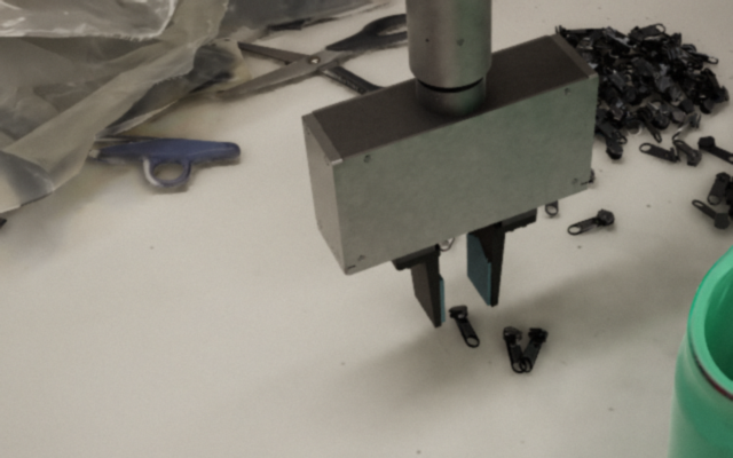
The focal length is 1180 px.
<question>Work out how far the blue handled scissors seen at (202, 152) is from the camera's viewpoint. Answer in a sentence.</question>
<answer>The scene depth at the blue handled scissors seen at (202, 152) is 870 millimeters.</answer>
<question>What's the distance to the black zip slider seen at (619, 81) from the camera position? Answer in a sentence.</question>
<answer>The distance from the camera to the black zip slider seen at (619, 81) is 887 millimeters.</answer>
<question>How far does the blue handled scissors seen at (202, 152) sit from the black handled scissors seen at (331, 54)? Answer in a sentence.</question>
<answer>Going straight from the black handled scissors seen at (331, 54) to the blue handled scissors seen at (202, 152) covers 149 millimeters.</answer>
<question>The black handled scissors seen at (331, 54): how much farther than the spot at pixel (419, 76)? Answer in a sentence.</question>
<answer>The additional distance from the camera to the black handled scissors seen at (331, 54), beyond the spot at pixel (419, 76), is 359 millimeters.</answer>
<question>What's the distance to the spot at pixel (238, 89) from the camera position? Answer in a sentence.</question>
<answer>From the lens, the spot at pixel (238, 89) is about 927 millimeters away.</answer>
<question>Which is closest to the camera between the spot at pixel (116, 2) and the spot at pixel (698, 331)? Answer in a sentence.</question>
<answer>Of the spot at pixel (698, 331) and the spot at pixel (116, 2), the one nearer the lens is the spot at pixel (698, 331).</answer>
